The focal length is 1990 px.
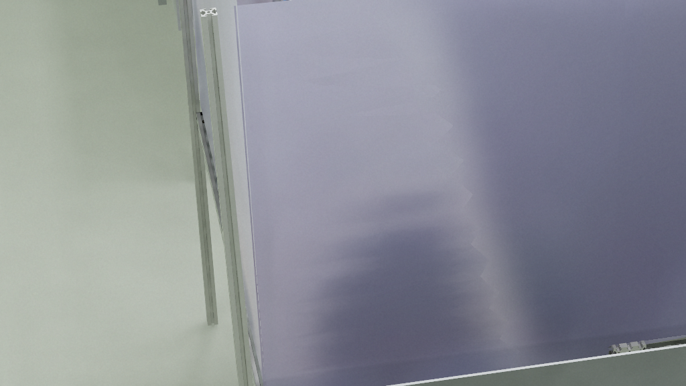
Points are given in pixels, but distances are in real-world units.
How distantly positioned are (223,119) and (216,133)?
34 mm

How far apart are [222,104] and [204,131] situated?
1366 mm

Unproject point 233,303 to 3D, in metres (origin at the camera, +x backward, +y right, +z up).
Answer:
(-4.050, -0.223, -0.226)

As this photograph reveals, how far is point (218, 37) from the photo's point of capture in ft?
12.204

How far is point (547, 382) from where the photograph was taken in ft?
9.465

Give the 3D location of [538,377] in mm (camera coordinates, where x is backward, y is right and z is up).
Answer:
(-2877, 282, -267)

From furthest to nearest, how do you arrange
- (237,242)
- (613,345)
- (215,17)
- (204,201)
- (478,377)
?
(204,201)
(613,345)
(237,242)
(215,17)
(478,377)

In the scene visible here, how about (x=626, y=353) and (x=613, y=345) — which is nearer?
(x=626, y=353)

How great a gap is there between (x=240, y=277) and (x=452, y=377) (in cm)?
122.5

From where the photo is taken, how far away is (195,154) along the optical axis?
5.353 metres

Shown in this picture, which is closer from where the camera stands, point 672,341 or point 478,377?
point 478,377

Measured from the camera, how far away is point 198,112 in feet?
17.116

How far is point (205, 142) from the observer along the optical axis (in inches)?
200.68

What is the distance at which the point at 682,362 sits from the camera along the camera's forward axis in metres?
2.910

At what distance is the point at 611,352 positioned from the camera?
4.335 metres

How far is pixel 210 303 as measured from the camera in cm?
564.5

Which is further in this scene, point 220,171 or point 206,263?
point 206,263

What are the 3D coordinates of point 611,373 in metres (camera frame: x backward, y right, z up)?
(-2.897, 0.390, -0.263)

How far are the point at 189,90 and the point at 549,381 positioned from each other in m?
2.518

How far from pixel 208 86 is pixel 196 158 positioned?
1.599m

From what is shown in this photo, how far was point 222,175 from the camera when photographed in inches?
152.83

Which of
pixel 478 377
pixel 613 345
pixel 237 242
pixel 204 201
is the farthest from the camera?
pixel 204 201

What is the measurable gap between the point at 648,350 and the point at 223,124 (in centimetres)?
120.5
